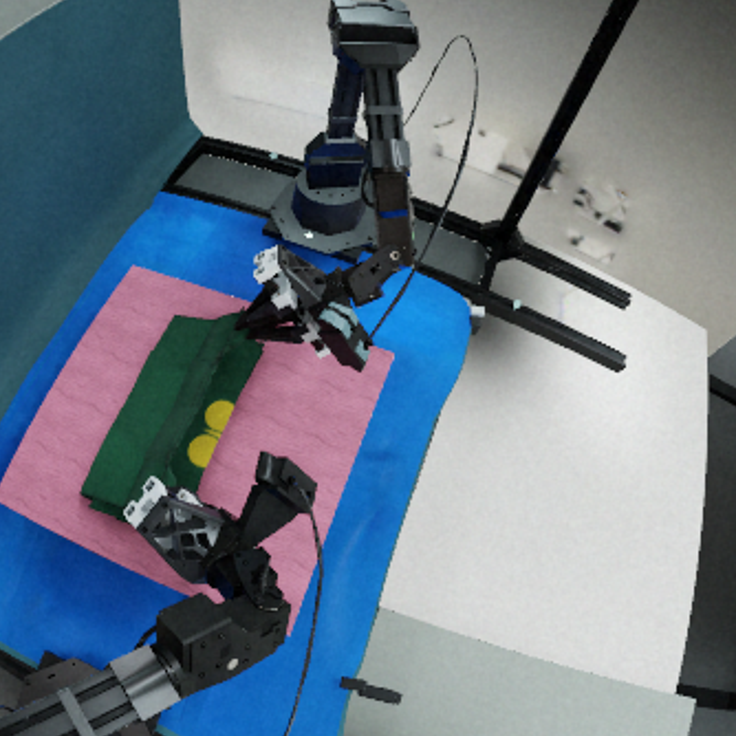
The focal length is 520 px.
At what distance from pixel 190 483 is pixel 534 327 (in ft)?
2.147

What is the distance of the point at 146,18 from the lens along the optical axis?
29.16 inches

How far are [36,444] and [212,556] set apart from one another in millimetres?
365

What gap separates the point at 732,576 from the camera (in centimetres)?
151.2

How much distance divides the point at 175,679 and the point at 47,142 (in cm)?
77.7

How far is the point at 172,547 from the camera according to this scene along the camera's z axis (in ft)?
1.451

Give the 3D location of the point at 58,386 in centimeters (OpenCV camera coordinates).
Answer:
(-43.8, 1.0, 65.3)

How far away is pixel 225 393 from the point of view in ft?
2.206

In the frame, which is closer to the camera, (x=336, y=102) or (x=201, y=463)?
(x=201, y=463)

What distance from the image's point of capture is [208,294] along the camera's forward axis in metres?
0.761

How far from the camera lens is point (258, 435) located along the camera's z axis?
65.9cm

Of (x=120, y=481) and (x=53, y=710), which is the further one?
(x=120, y=481)

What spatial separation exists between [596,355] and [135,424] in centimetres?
79.2

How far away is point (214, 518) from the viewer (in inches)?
17.52

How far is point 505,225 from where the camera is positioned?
98.0 cm

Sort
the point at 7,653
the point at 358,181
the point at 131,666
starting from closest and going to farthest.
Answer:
the point at 131,666, the point at 7,653, the point at 358,181

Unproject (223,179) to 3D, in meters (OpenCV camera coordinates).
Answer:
(-0.304, -0.407, 1.038)

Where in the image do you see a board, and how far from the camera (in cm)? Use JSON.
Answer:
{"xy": [153, 296], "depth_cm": 74.7}
